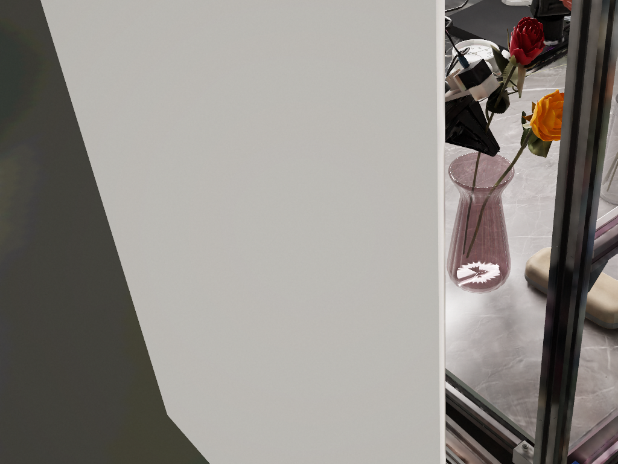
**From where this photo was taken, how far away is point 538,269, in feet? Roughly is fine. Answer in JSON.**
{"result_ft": 5}

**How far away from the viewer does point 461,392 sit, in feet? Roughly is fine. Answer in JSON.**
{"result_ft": 4}

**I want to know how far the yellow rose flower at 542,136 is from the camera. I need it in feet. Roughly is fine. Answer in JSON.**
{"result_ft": 4}

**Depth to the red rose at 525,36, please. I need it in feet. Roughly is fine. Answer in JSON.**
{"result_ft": 4}

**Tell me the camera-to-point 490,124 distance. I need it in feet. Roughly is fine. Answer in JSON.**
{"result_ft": 6}

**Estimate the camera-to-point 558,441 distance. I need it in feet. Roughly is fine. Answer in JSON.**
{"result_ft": 3}

